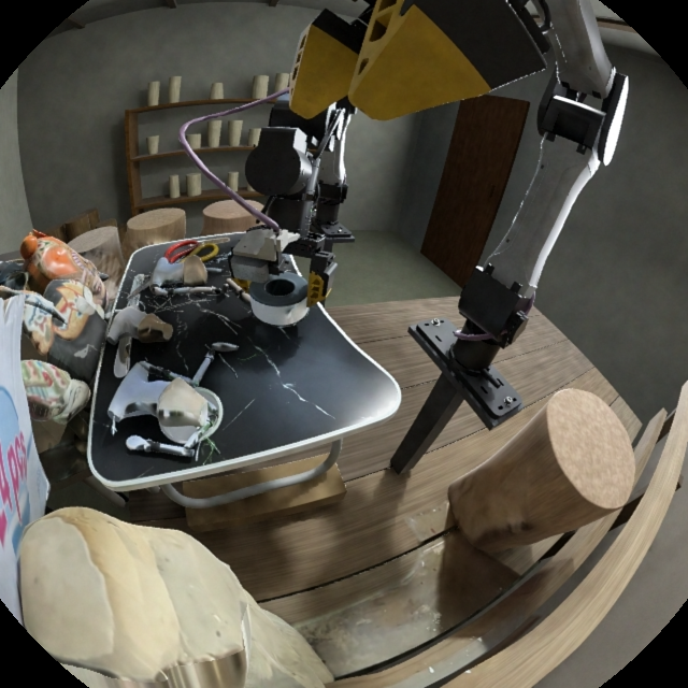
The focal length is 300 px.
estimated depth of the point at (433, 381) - 34.7 inches
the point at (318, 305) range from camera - 19.4 inches
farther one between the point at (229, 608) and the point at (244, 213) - the point at (244, 213)
